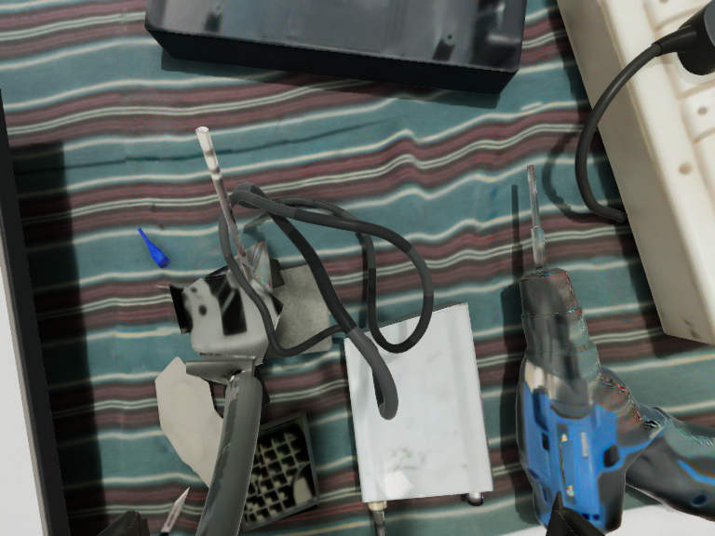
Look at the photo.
### Figure out whether the point at <424, 355> or the grey soldering iron seen at <236, 438> is nearer the camera.
the grey soldering iron seen at <236, 438>

### Can you tell me which is farther away, the point at <639, 242> or the blue black cordless drill seen at <563, 386>?
the point at <639, 242>

### Say which is nearer to the lens: the point at <429, 21> or the coiled dark grey cable seen at <384, 380>.
the coiled dark grey cable seen at <384, 380>

### How far is the grey soldering iron seen at <236, 438> located from the coiled dark grey cable seen at <384, 380>?
8.3 centimeters

### Has the point at <39, 400> got more than 9 centimeters of space between it and the camera? Answer yes or no.
yes

### At what distance from the camera does the point at <189, 465> appear?
27.1 centimeters

